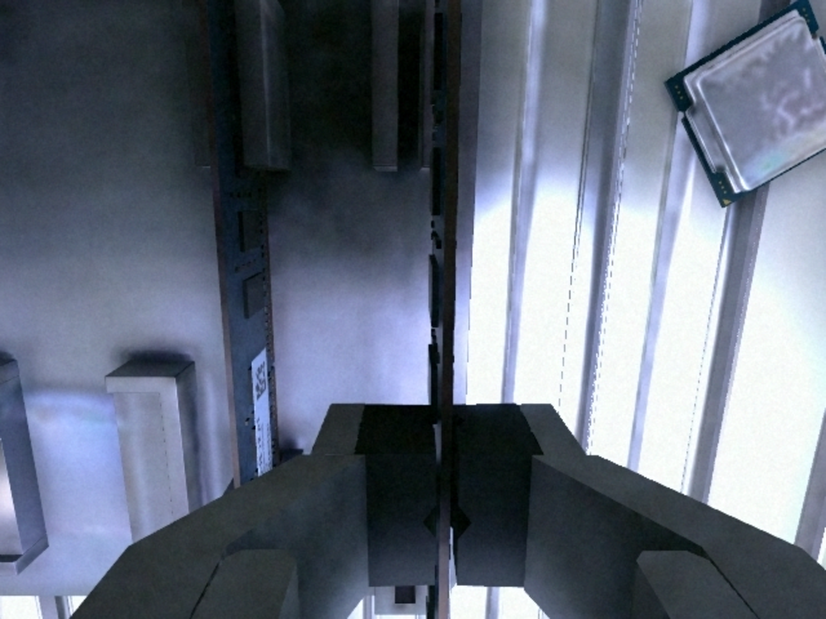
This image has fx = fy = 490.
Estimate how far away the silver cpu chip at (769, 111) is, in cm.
12.4
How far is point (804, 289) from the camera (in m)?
0.138
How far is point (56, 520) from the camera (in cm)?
14.2
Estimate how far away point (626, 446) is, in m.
0.148
